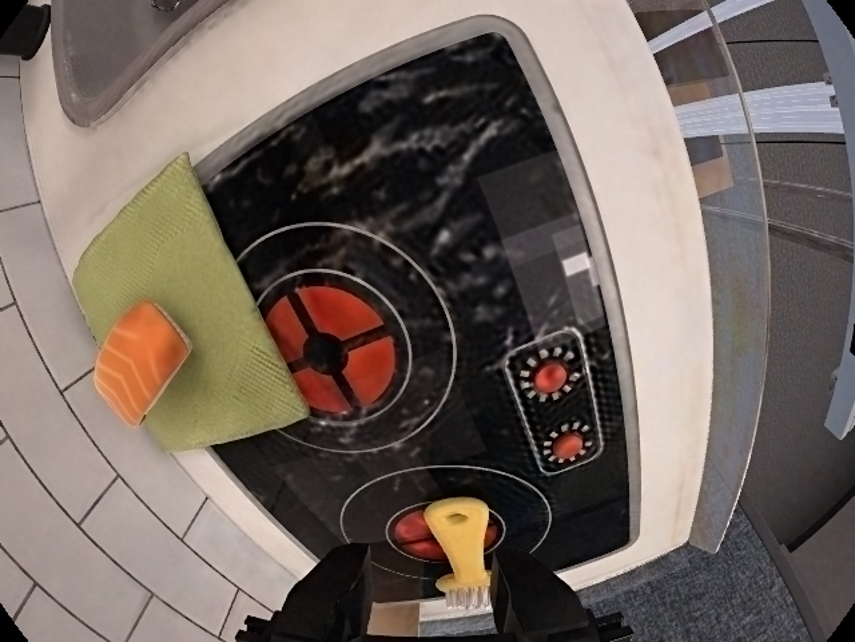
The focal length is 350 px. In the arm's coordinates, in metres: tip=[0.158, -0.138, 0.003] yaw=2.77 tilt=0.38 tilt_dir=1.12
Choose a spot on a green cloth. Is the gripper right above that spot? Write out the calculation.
Green cloth: at (239, 349)
Where the gripper would land: (434, 479)
Offset right in the image ~ -0.071 m
Offset up in the image ~ 0.061 m
Image right, in the arm's axes = (cos(yaw), sin(yaw)) = (cos(2.77), sin(2.77)) = (-0.932, 0.363)
Image up, in the arm's axes = (-sin(yaw), cos(yaw)) = (-0.363, -0.932)
Move = offset right * image right + offset up * image up = -0.071 * (-0.932, 0.363) + 0.061 * (-0.363, -0.932) = (0.044, -0.083) m
New position = tip + move = (0.158, -0.138) + (0.044, -0.083) = (0.202, -0.221) m
Distance to move = sqrt(0.044**2 + (-0.083)**2) = 0.094 m
Lined up (within 0.02 m)? 0.094 >= 0.02, so no
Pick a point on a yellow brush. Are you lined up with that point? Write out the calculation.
Yellow brush: at (472, 587)
Where the gripper would land: (434, 479)
Offset right in the image ~ 0.021 m
Offset up in the image ~ -0.071 m
Image right, in the arm's axes = (cos(yaw), sin(yaw)) = (cos(2.77), sin(2.77)) = (-0.932, 0.363)
Image up, in the arm's axes = (-sin(yaw), cos(yaw)) = (-0.363, -0.932)
Move = offset right * image right + offset up * image up = 0.021 * (-0.932, 0.363) + (-0.071) * (-0.363, -0.932) = (0.006, 0.074) m
New position = tip + move = (0.158, -0.138) + (0.006, 0.074) = (0.164, -0.064) m
Distance to move = sqrt(0.006**2 + 0.074**2) = 0.074 m
Lined up (within 0.02 m)? 0.074 >= 0.02, so no
